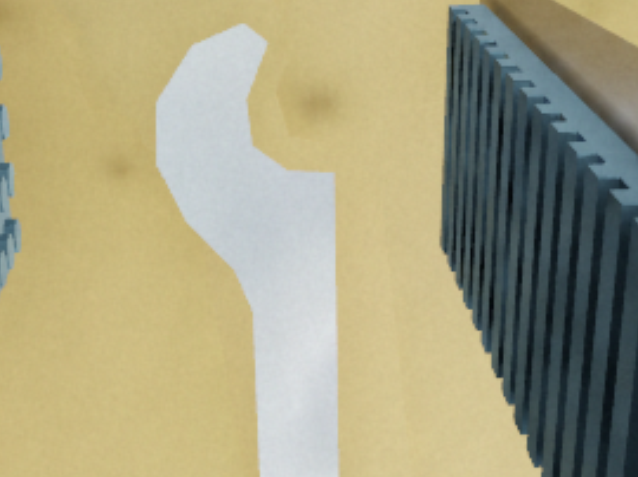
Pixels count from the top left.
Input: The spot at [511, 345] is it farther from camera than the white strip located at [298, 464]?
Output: no
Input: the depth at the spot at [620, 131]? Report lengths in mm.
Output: 72mm
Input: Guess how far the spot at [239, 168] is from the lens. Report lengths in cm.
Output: 16.6cm
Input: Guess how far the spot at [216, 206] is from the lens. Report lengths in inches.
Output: 6.6in
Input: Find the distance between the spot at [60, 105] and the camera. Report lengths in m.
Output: 0.163m
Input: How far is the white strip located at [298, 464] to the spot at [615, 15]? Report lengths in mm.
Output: 73mm
